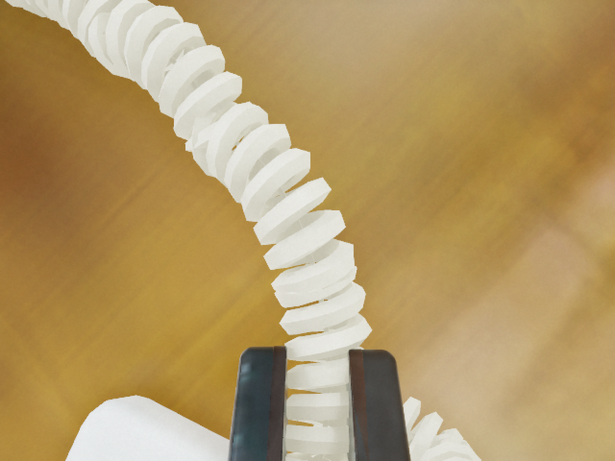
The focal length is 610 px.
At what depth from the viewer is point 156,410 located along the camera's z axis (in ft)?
0.44

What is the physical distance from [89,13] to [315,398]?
0.07 metres

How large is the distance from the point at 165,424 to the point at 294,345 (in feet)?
0.18

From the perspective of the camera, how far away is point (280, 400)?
0.08m

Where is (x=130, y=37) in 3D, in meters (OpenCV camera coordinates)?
(-0.027, -0.030, 0.093)

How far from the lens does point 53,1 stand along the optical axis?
10.3 centimetres

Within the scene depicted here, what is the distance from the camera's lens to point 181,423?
5.20 inches

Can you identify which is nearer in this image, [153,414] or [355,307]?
[355,307]

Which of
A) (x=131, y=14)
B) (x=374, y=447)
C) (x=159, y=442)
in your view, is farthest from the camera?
(x=159, y=442)

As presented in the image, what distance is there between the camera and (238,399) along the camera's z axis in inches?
3.12

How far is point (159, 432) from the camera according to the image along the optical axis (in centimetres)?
12.4

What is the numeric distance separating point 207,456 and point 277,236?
0.06m

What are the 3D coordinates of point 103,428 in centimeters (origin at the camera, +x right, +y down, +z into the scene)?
(-4.2, 4.1, 12.6)

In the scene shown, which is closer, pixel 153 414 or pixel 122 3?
pixel 122 3

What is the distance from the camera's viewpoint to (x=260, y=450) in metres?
0.07

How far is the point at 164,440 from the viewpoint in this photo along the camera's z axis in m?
0.12

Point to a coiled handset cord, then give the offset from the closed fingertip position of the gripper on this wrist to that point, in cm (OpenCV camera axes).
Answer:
(180,51), offset (-2.3, -5.5, 0.9)
